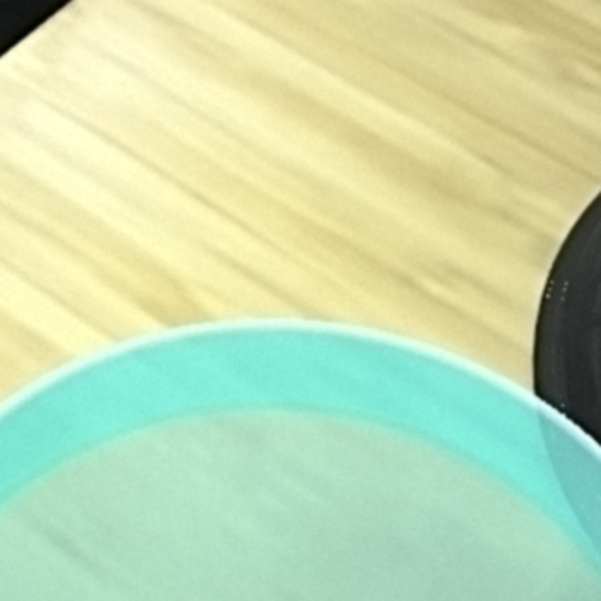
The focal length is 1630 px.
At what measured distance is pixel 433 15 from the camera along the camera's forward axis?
0.30 m

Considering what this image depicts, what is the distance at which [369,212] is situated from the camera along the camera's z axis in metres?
0.27

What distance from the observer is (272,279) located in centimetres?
26.2

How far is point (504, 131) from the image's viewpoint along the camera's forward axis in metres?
0.28

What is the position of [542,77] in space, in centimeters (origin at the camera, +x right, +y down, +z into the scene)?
(4.2, -3.9, 29.3)

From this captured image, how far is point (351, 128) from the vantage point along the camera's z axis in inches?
11.17

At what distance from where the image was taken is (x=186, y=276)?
0.859ft

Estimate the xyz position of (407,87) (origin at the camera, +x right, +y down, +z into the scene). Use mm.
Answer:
(18, -37, 290)

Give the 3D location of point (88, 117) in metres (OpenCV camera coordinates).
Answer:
(-0.037, -0.032, 0.282)

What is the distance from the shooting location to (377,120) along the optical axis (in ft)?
0.94

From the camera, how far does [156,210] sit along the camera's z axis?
0.27 m

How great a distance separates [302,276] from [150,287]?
0.080 feet

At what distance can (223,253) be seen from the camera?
26.5 cm
